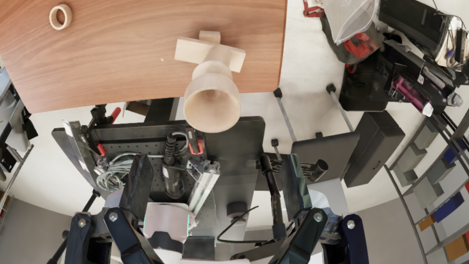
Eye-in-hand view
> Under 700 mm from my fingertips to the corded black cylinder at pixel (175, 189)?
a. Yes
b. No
a. Yes
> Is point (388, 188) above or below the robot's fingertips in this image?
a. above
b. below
b. below
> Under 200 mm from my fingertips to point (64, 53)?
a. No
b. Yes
a. No
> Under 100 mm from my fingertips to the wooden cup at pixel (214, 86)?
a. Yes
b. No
a. Yes
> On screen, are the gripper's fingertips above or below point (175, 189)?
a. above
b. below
a. above
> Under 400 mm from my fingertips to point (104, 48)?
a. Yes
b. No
a. Yes
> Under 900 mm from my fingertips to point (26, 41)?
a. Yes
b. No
a. Yes
